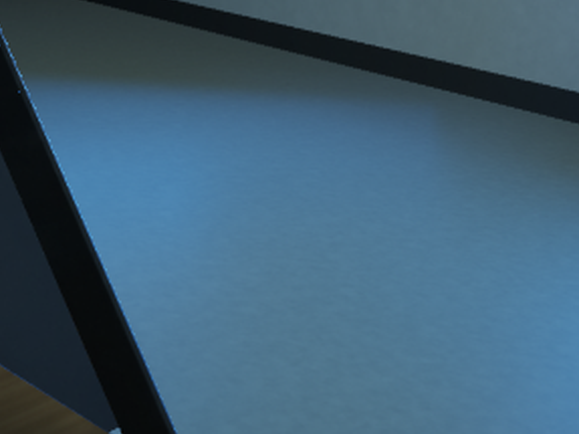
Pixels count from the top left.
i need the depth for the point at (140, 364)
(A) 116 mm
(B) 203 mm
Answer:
B
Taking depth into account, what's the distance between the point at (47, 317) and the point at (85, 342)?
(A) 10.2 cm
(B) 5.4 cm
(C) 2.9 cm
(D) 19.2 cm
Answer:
B
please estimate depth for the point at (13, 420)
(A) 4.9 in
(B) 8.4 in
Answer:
B
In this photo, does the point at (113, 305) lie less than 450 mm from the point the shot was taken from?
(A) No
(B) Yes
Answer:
B
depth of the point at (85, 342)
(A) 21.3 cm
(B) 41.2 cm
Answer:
A
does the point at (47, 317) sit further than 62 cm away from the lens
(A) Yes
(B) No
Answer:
B
